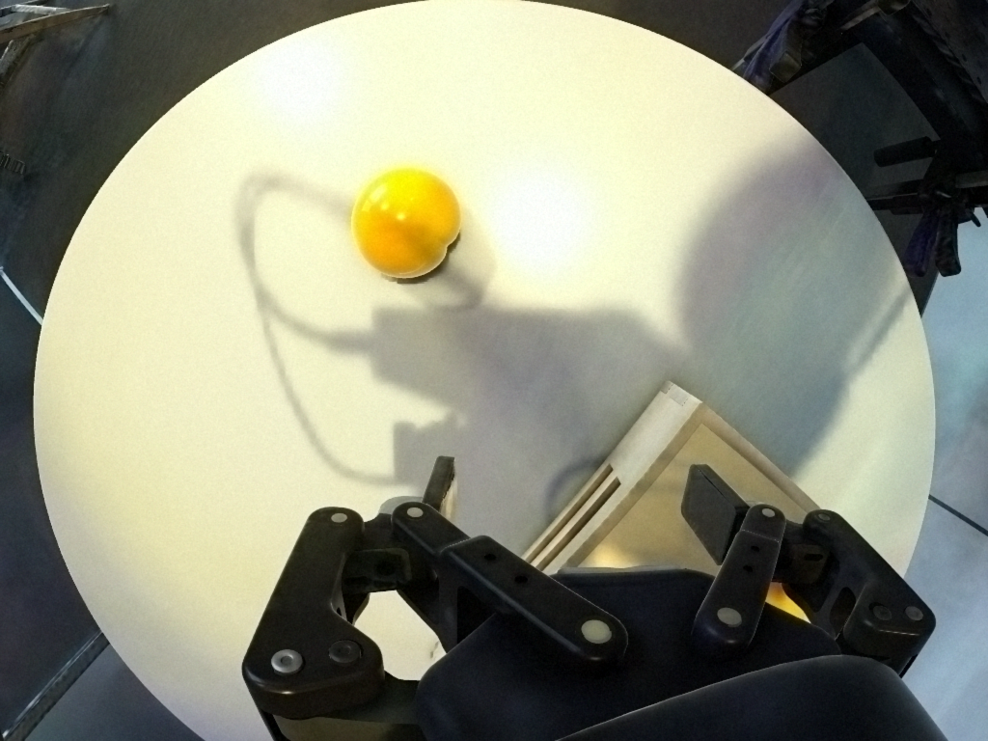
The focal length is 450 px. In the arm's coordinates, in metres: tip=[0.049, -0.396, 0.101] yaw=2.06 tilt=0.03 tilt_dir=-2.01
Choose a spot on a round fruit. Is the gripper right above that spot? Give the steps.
Round fruit: at (402, 241)
Spot straight below the gripper: (544, 394)
Offset right in the image ≈ -0.081 m
Offset up in the image ≈ 0.085 m
Image right, in the arm's axes = (cos(yaw), sin(yaw)) = (cos(2.06), sin(2.06)) = (-0.470, 0.883)
Image up, in the arm's axes = (-sin(yaw), cos(yaw)) = (-0.883, -0.470)
Move = offset right × image right + offset up × image up = -0.081 × (-0.470, 0.883) + 0.085 × (-0.883, -0.470) = (-0.037, -0.111) m
Target = tip + move = (0.049, -0.396) + (-0.037, -0.111) = (0.012, -0.507) m
Length of the move = √((-0.037)² + (-0.111)²) = 0.117 m
Lined up (within 0.02 m)? 0.117 ≥ 0.02, so no
